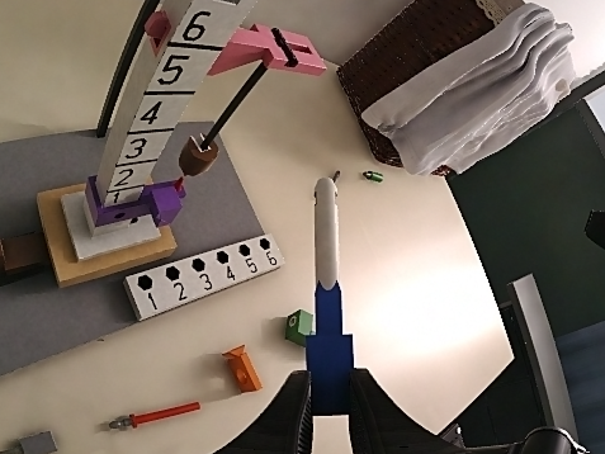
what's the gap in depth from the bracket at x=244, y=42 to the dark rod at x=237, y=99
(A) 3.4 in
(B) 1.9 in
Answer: B
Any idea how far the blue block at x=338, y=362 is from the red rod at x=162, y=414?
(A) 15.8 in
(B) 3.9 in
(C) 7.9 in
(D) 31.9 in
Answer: C
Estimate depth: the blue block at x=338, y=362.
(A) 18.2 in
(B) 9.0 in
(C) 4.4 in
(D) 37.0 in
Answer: C
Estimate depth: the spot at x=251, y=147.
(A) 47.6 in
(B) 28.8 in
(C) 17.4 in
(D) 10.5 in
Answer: C
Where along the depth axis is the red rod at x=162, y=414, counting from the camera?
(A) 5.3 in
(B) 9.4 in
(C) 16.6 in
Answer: B
